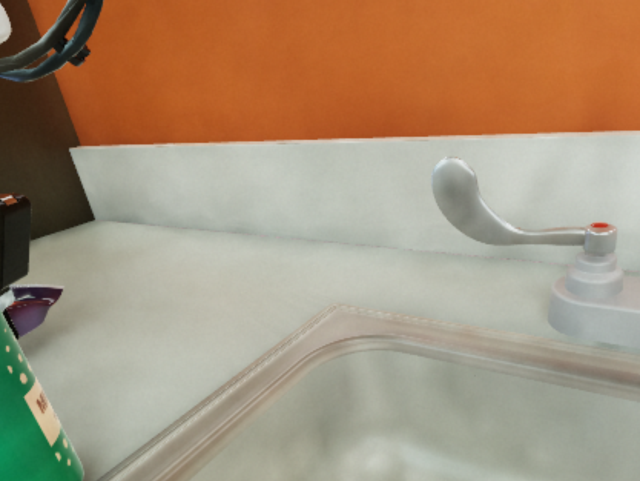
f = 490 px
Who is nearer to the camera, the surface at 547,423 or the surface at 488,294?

the surface at 547,423

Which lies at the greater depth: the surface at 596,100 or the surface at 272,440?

the surface at 596,100

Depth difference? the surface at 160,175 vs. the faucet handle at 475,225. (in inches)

approximately 14.0 in

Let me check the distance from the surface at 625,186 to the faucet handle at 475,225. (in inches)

approximately 5.2 in

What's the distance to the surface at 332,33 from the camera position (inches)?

approximately 18.5 in

